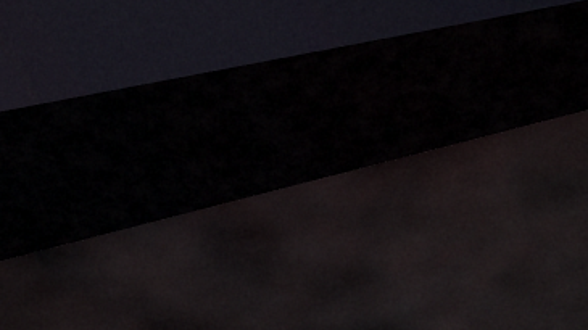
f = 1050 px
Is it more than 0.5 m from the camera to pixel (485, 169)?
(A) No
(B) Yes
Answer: B
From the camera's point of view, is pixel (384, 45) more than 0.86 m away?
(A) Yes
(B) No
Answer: A
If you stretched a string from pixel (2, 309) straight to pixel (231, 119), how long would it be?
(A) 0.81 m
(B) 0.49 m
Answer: B
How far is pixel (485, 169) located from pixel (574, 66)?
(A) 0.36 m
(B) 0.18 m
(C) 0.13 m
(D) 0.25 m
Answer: B
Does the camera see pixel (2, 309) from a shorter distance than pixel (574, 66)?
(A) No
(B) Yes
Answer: A
